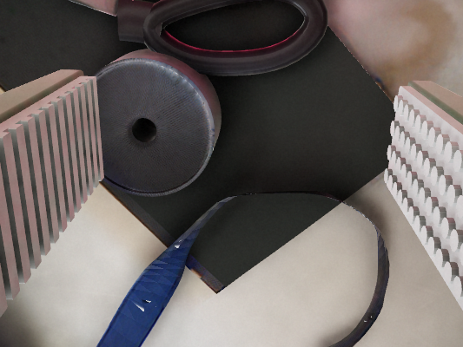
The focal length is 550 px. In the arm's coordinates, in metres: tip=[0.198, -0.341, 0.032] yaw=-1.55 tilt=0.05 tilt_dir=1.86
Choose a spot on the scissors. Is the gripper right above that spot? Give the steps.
Scissors: at (137, 15)
Spot straight below the gripper: (260, 62)
Offset right in the picture ≈ -0.045 m
Offset up in the picture ≈ 0.015 m
Picture right, in the arm's axes = (cos(yaw), sin(yaw)) = (cos(-1.55), sin(-1.55)) = (0.021, -1.000)
Picture up, in the arm's axes = (-sin(yaw), cos(yaw)) = (1.000, 0.021)
Move = offset right * picture right + offset up * picture up = -0.045 * (0.021, -1.000) + 0.015 * (1.000, 0.021) = (0.014, 0.045) m
New position = tip + move = (0.198, -0.341) + (0.014, 0.045) = (0.212, -0.296) m
Distance to move = sqrt(0.014^2 + 0.045^2) = 0.047 m
Lined up (within 0.02 m)? 0.047 >= 0.02, so no
